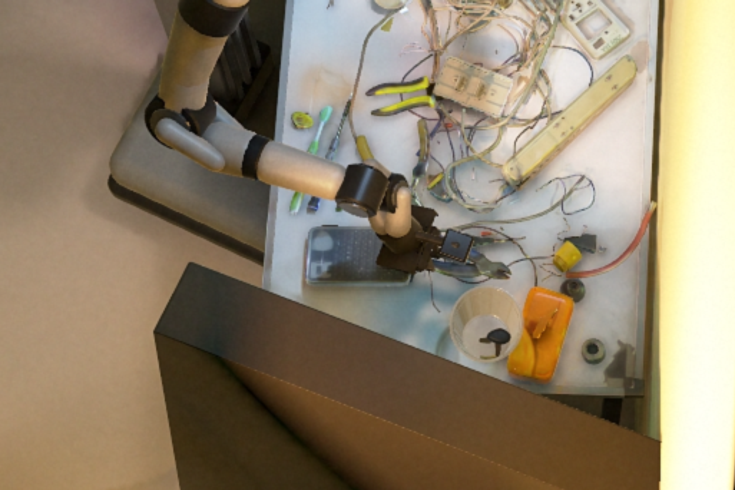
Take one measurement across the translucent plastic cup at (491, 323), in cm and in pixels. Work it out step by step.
Actual span: about 11.0 cm
Opposite edges: (449, 323), (524, 323)
Span in pixels = 524 - 449 = 75 px
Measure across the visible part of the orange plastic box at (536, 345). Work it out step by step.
Actual span: about 14.2 cm
Opposite edges: (526, 380), (554, 291)
Span in pixels = sqrt((554 - 526)^2 + (380 - 291)^2) = 93 px
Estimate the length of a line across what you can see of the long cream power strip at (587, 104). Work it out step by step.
Actual span: about 28.0 cm
Opposite edges: (505, 183), (634, 60)
Span in pixels = sqrt((634 - 505)^2 + (183 - 60)^2) = 178 px
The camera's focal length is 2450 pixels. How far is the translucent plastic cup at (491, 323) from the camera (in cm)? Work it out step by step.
Distance = focal length * actual span / span in pixels = 2450 * 11.0 / 75 = 359.3 cm
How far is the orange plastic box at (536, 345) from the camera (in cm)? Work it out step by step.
Distance = focal length * actual span / span in pixels = 2450 * 14.2 / 93 = 374.1 cm
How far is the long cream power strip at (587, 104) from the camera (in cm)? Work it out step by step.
Distance = focal length * actual span / span in pixels = 2450 * 28.0 / 178 = 385.4 cm
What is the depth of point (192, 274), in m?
3.292
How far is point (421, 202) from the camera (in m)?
3.770
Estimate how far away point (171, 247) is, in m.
4.545
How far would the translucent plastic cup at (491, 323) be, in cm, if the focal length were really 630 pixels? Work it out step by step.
Distance = focal length * actual span / span in pixels = 630 * 11.0 / 75 = 92.4 cm
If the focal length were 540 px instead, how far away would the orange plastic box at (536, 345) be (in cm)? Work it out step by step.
Distance = focal length * actual span / span in pixels = 540 * 14.2 / 93 = 82.5 cm
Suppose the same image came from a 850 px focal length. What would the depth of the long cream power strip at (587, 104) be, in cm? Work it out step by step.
Distance = focal length * actual span / span in pixels = 850 * 28.0 / 178 = 133.7 cm
